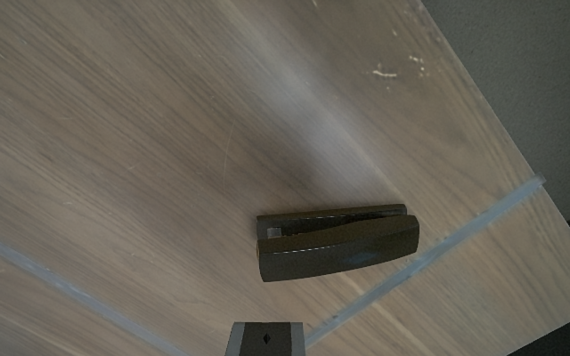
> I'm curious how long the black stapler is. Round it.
Estimated 6 inches.
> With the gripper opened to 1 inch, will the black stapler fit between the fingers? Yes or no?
no
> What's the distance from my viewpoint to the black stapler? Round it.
Estimated at 7 inches.
